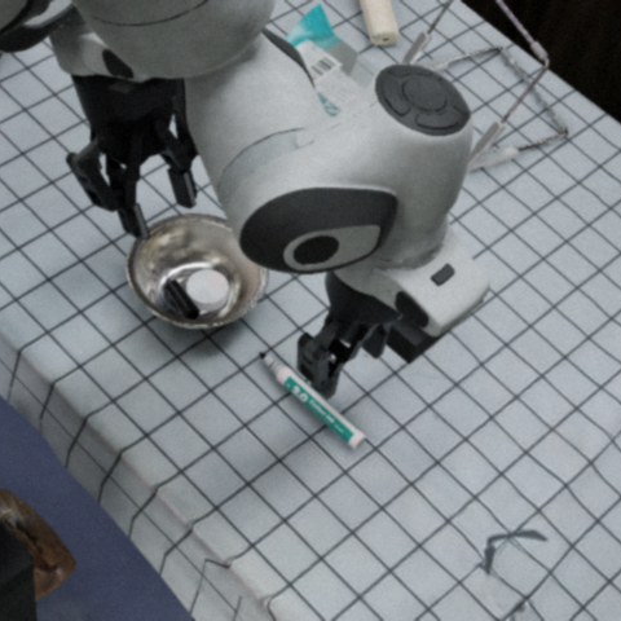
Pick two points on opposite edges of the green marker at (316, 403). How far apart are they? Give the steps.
True size: about 13.5 cm
Edge pixels: (259, 352), (362, 444)
Size in pixels = sqrt((362 - 259)^2 + (444 - 352)^2) = 138 px
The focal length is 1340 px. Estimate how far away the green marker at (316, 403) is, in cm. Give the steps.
Distance = focal length * true size / size in pixels = 1340 * 13.5 / 138 = 131.1 cm
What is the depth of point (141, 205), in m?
1.365
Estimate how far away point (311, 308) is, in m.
1.329
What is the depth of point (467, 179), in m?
1.465
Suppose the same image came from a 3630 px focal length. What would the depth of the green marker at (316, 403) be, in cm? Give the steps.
Distance = focal length * true size / size in pixels = 3630 * 13.5 / 138 = 355.1 cm
